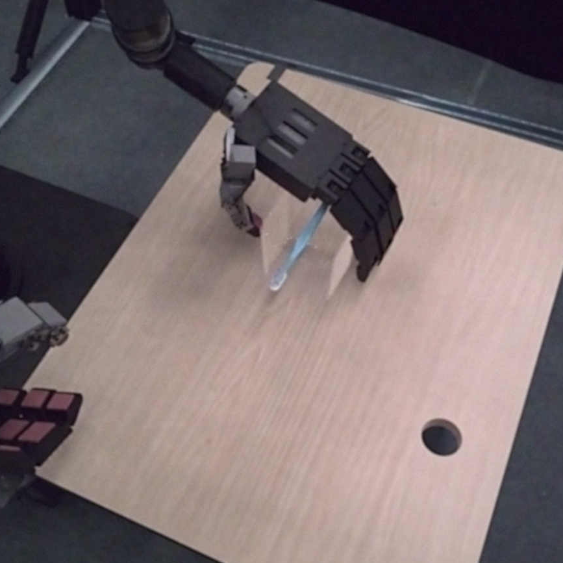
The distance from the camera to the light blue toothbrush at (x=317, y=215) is 1.05 m.
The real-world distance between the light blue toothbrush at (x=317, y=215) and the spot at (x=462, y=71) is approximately 1.43 m.
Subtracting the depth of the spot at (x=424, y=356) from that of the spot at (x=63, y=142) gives 1.07 m.
